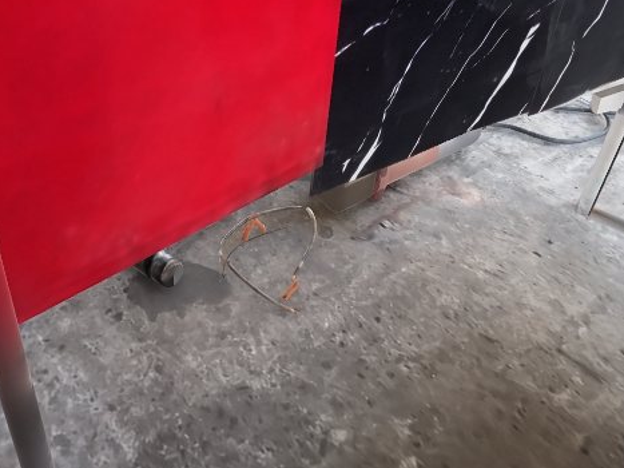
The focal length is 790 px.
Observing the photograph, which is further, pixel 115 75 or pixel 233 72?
pixel 233 72

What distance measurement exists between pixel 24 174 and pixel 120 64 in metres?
0.094

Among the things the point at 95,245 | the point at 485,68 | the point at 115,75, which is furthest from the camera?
the point at 485,68

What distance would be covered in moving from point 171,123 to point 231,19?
0.084 m

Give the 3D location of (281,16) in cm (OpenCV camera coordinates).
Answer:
(-2.3, -15.8, 57.7)

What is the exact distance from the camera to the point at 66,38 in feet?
1.528

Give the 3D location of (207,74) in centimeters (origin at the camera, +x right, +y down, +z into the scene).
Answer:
(-7.4, -11.3, 56.0)

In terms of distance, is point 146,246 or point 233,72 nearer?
point 233,72

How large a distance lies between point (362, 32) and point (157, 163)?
0.209 metres

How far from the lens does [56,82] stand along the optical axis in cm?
47.8

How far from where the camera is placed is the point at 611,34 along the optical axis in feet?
2.930

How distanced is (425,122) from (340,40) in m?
0.171

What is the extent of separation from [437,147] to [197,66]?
607 millimetres

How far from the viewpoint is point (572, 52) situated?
2.851 ft

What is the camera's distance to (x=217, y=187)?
25.08 inches

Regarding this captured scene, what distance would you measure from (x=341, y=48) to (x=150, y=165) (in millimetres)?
192

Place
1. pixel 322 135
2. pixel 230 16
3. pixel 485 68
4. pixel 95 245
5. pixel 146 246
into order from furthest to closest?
pixel 485 68 > pixel 322 135 > pixel 146 246 > pixel 95 245 > pixel 230 16

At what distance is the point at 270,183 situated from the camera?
68.2 centimetres

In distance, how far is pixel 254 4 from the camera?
1.814 feet

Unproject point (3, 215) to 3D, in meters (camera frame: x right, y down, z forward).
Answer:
(-0.202, -0.012, 0.508)

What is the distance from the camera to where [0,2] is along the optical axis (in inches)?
16.75

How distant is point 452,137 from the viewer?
32.65 inches

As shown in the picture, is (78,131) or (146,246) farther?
(146,246)
